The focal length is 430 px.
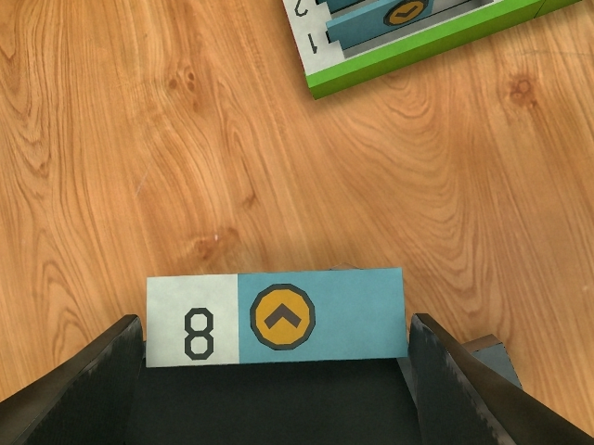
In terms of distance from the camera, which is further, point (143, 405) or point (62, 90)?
point (62, 90)

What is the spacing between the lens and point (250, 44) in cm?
22.9

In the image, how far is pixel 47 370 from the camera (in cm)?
24.5

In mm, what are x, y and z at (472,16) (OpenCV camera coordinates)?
(77, -91, 189)

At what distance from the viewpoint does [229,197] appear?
227 mm

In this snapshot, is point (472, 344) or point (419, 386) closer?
point (419, 386)

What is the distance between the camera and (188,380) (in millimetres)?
174

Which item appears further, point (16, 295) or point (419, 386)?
point (16, 295)

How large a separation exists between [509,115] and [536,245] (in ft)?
0.20

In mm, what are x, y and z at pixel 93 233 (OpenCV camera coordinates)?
(-116, 6, 243)

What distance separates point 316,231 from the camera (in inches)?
8.55

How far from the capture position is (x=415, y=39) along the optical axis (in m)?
0.19

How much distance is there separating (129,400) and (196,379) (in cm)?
5.9

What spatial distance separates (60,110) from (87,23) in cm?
5.3

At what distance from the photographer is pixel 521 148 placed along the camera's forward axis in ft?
0.65

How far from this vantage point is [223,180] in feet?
0.75

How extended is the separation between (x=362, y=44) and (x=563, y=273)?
143mm

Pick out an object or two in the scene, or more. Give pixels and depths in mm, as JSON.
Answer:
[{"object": "flat rectangular slab", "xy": [275, 323], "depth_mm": 124}]
